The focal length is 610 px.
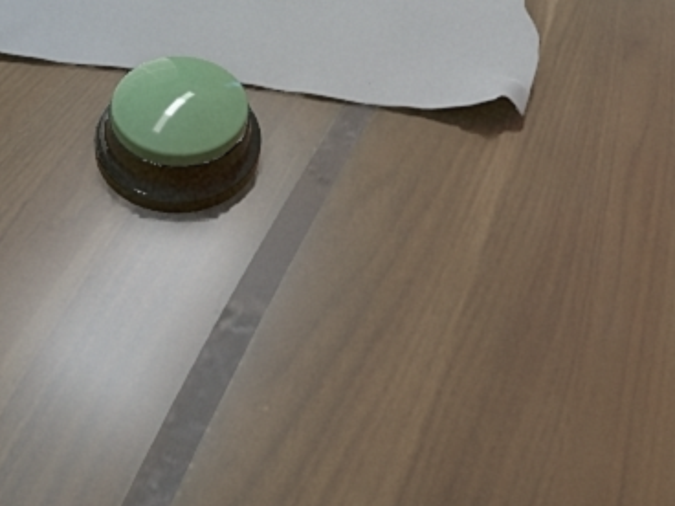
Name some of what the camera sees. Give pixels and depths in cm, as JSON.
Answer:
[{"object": "white handkerchief", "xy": [389, 4], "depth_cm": 41.9}, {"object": "green button", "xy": [200, 147], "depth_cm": 27.3}]

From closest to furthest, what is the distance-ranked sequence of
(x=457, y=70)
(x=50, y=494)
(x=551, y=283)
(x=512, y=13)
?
1. (x=50, y=494)
2. (x=551, y=283)
3. (x=457, y=70)
4. (x=512, y=13)

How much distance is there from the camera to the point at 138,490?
0.22 metres

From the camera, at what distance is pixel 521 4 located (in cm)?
46.2

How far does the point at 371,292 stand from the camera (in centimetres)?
29.5

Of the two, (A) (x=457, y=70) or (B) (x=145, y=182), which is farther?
(A) (x=457, y=70)

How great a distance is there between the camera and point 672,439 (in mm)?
287

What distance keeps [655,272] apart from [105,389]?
32.3 cm

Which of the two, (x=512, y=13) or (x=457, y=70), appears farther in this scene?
(x=512, y=13)

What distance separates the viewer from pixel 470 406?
0.900ft

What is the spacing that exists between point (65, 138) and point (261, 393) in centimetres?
17.1

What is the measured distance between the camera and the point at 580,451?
0.27 metres

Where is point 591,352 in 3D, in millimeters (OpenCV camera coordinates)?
(137, 55, 306)

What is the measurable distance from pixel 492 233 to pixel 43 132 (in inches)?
10.04

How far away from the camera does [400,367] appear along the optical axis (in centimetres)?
27.7

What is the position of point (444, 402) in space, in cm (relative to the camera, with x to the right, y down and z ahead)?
(4.9, 7.0, 27.3)

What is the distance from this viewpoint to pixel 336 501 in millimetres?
238

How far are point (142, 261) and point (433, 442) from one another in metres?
0.16
